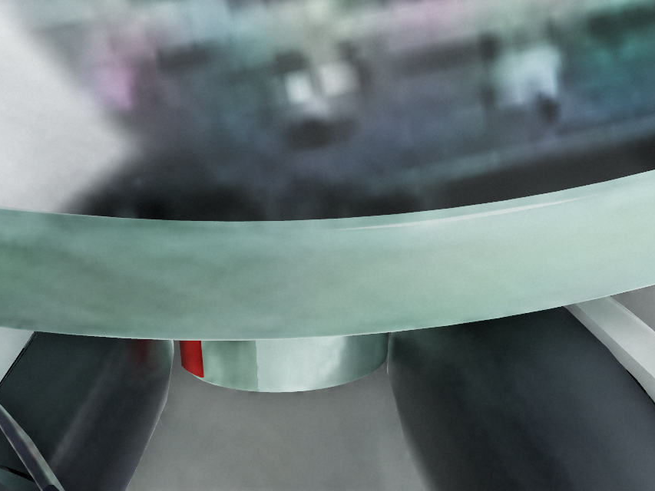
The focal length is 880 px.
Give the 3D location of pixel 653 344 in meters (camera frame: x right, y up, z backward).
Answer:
(0.032, -0.010, -0.085)

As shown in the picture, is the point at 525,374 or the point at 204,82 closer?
the point at 204,82

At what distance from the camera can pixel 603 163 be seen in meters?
0.063

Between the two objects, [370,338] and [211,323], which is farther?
[370,338]

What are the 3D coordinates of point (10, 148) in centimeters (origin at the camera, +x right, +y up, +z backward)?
(-2.2, 0.7, -6.0)

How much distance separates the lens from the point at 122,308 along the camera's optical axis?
0.066m

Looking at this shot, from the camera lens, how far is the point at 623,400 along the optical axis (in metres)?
0.081

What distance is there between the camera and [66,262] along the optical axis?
0.063 metres

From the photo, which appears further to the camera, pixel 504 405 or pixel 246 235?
pixel 504 405

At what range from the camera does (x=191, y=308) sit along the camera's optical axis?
6.6 cm

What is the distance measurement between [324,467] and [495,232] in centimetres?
8.6

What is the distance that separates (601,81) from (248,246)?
28 millimetres

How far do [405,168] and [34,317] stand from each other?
1.19 inches

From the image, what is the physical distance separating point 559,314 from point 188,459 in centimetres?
7.3

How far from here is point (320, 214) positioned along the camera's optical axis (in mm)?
63

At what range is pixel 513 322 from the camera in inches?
3.47

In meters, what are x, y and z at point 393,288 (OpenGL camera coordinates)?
(0.005, -0.003, -0.067)

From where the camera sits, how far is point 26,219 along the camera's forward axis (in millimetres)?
61

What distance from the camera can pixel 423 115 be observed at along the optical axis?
0.203ft
